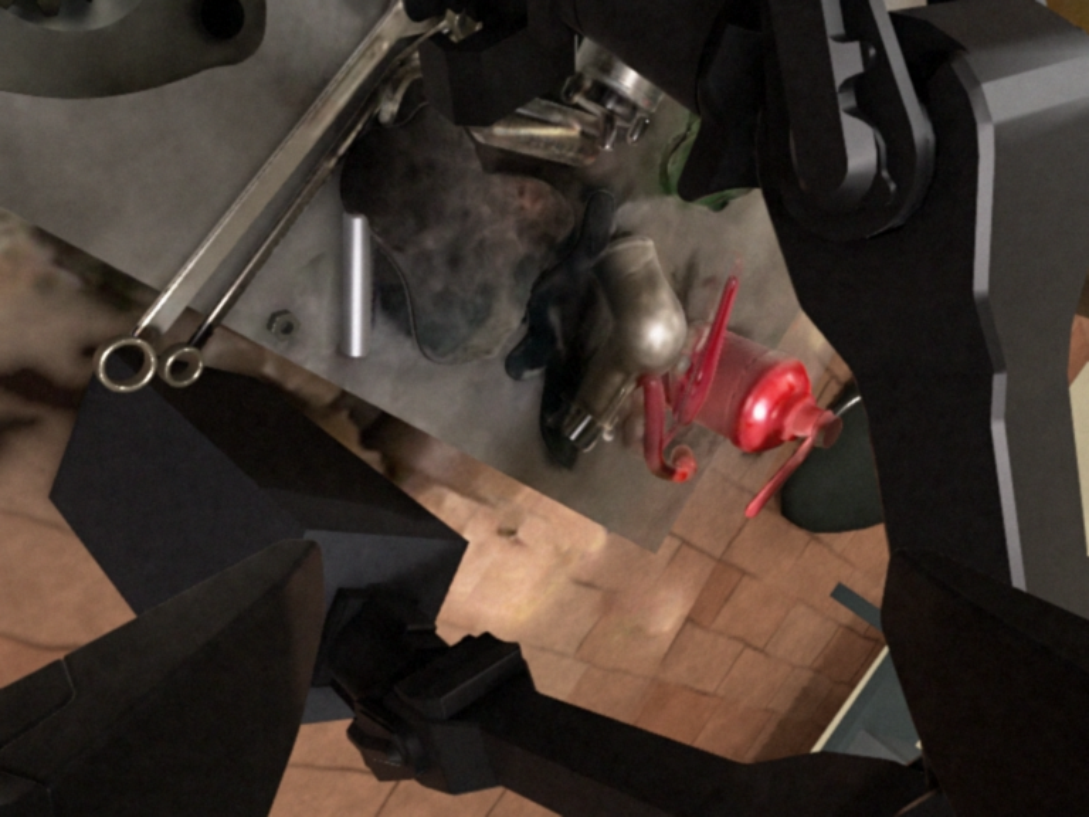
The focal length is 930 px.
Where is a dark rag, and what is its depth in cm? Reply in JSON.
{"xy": [574, 278], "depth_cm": 60.5}
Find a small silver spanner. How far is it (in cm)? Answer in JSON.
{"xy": [318, 176], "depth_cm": 45.7}
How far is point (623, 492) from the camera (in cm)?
76.2
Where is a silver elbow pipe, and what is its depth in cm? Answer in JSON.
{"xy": [624, 363], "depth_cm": 61.2}
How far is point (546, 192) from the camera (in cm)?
54.9
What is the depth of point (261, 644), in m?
0.09
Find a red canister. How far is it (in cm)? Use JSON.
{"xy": [747, 382], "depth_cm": 67.3}
